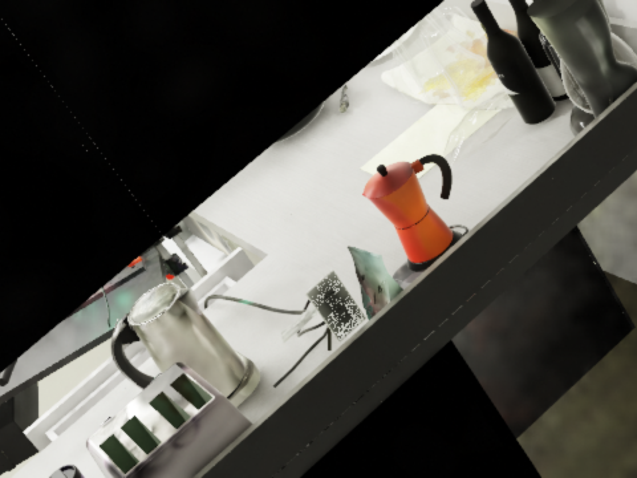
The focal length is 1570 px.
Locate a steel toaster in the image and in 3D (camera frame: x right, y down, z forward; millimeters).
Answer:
[125, 445], at (-340, 363, 2752)

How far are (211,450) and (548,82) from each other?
1.082 metres

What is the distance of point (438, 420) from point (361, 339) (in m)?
0.247

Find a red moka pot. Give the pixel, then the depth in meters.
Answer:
(401,183), 2.875 meters

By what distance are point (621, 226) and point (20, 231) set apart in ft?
6.277

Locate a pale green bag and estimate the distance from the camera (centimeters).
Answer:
[380, 295], 284.8 centimeters

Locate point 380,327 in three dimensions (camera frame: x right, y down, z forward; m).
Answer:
(0.110, 0.158, 2.801)

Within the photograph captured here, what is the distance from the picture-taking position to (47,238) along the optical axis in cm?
247.0

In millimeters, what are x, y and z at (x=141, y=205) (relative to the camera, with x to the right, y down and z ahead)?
(-287, -55, 2530)

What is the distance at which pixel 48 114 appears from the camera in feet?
7.950

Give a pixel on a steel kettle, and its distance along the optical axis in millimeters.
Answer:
(187,328), 2933 millimeters

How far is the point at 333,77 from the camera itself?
2637mm

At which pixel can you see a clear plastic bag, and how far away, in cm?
(486, 117), 326.8 cm

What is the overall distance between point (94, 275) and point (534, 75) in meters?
1.111

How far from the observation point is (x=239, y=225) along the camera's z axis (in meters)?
3.596

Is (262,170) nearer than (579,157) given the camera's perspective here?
No

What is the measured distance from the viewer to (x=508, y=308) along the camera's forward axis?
3.713 m

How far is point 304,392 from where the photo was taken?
2.760 m

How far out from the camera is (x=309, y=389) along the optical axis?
276.4cm

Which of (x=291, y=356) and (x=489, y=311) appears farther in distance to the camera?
(x=489, y=311)

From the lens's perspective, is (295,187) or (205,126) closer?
(205,126)

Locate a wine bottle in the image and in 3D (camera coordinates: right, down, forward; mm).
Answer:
(523,79), at (415, -324, 3175)

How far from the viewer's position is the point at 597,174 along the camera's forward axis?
294.4 cm
